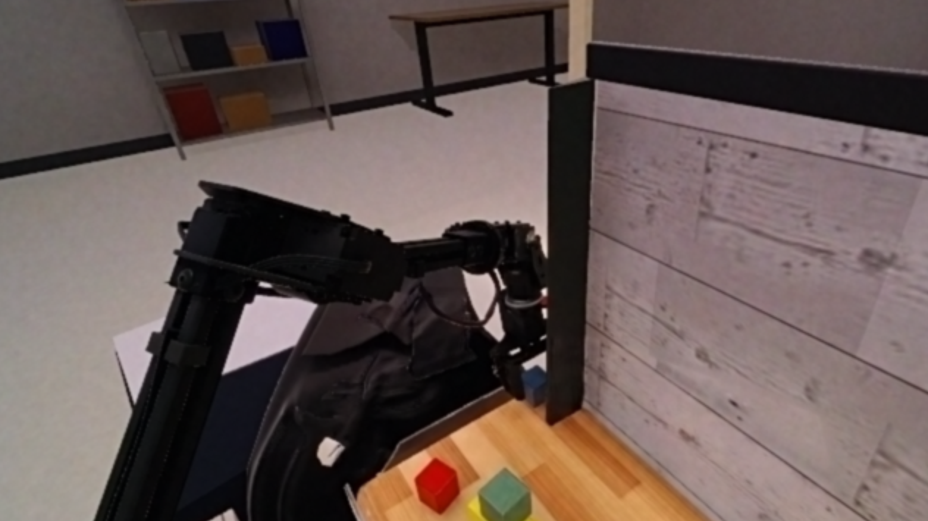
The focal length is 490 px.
depth reading for the green block at (510, 499) (meters): 0.360
depth reading for the red cube at (433, 477) (meters): 0.443
the green block at (510, 499) span across (meters): 0.041
the red cube at (433, 477) width, estimated (meters): 0.042
